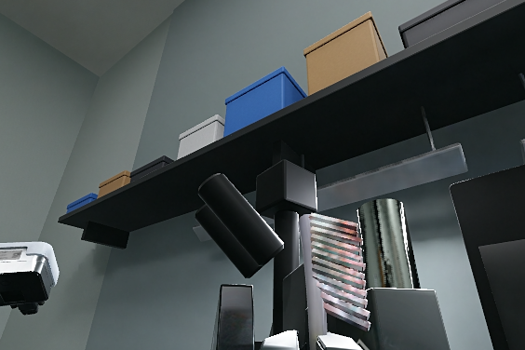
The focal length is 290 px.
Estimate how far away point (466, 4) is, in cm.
41.6
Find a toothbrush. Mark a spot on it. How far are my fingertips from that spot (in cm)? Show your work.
Where the fingertips would meet: pixel (299, 338), depth ~ 8.4 cm
Toothbrush: pixel (333, 278), depth ~ 7.8 cm
Forward = object depth - fingertip depth = 7.8 - 8.4 = -0.6 cm
Right of the fingertips ~ 0.9 cm
Down from the fingertips ~ -1.9 cm
Distance = sqrt(forward**2 + right**2 + down**2) = sqrt((-0.6)**2 + 0.9**2 + (-1.9)**2) = 2.2 cm
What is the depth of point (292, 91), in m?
0.619
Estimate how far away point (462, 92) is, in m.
0.461
